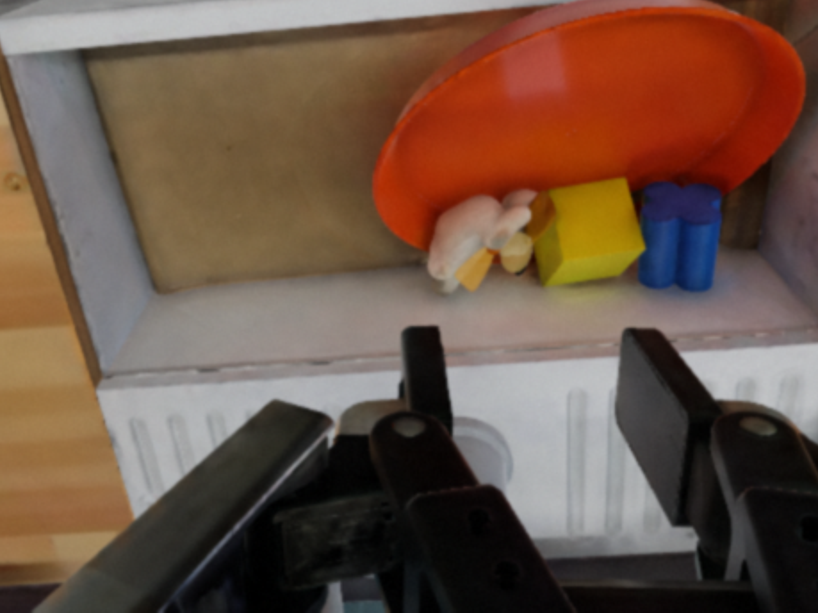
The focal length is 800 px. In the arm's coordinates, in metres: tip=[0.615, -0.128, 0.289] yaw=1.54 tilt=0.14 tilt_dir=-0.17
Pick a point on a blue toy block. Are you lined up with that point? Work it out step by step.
Blue toy block: pixel (678, 246)
Going straight down, the gripper lands at: (464, 112)
Gap right in the image ≈ 0.106 m
Gap up in the image ≈ -0.072 m
Image right, in the arm's axes = (cos(yaw), sin(yaw)) = (cos(1.54), sin(1.54)) = (0.031, 1.000)
Image up, in the arm's axes = (-sin(yaw), cos(yaw)) = (-1.000, 0.031)
Move = gap right × image right + gap up × image up = 0.106 × (0.031, 1.000) + (-0.072) × (-1.000, 0.031) = (0.075, 0.104) m
New position = tip + move = (0.615, -0.128) + (0.075, 0.104) = (0.690, -0.024) m
Distance to move = √(0.075² + 0.104²) = 0.128 m
Lined up (within 0.02 m)? 0.128 ≥ 0.02, so no
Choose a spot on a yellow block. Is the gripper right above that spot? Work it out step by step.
Yellow block: pixel (590, 223)
Going straight down, the gripper lands at: (464, 112)
Gap right in the image ≈ 0.066 m
Gap up in the image ≈ -0.064 m
Image right, in the arm's axes = (cos(yaw), sin(yaw)) = (cos(1.54), sin(1.54)) = (0.031, 1.000)
Image up, in the arm's axes = (-sin(yaw), cos(yaw)) = (-1.000, 0.031)
Move = gap right × image right + gap up × image up = 0.066 × (0.031, 1.000) + (-0.064) × (-1.000, 0.031) = (0.066, 0.064) m
New position = tip + move = (0.615, -0.128) + (0.066, 0.064) = (0.681, -0.064) m
Distance to move = √(0.066² + 0.064²) = 0.092 m
Lined up (within 0.02 m)? 0.092 ≥ 0.02, so no
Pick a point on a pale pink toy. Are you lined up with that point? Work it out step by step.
Pale pink toy: pixel (490, 234)
Going straight down, the gripper lands at: (464, 112)
Gap right in the image ≈ 0.016 m
Gap up in the image ≈ -0.064 m
Image right, in the arm's axes = (cos(yaw), sin(yaw)) = (cos(1.54), sin(1.54)) = (0.031, 1.000)
Image up, in the arm's axes = (-sin(yaw), cos(yaw)) = (-1.000, 0.031)
Move = gap right × image right + gap up × image up = 0.016 × (0.031, 1.000) + (-0.064) × (-1.000, 0.031) = (0.064, 0.014) m
New position = tip + move = (0.615, -0.128) + (0.064, 0.014) = (0.679, -0.114) m
Distance to move = √(0.064² + 0.014²) = 0.066 m
Lined up (within 0.02 m)? 0.066 ≥ 0.02, so no
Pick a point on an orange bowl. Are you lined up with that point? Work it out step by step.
Orange bowl: pixel (720, 79)
Going straight down, the gripper lands at: (464, 112)
Gap right in the image ≈ 0.110 m
Gap up in the image ≈ 0.010 m
Image right, in the arm's axes = (cos(yaw), sin(yaw)) = (cos(1.54), sin(1.54)) = (0.031, 1.000)
Image up, in the arm's axes = (-sin(yaw), cos(yaw)) = (-1.000, 0.031)
Move = gap right × image right + gap up × image up = 0.110 × (0.031, 1.000) + 0.010 × (-1.000, 0.031) = (-0.007, 0.110) m
New position = tip + move = (0.615, -0.128) + (-0.007, 0.110) = (0.608, -0.018) m
Distance to move = √((-0.007)² + 0.110²) = 0.110 m
Lined up (within 0.02 m)? 0.110 ≥ 0.02, so no
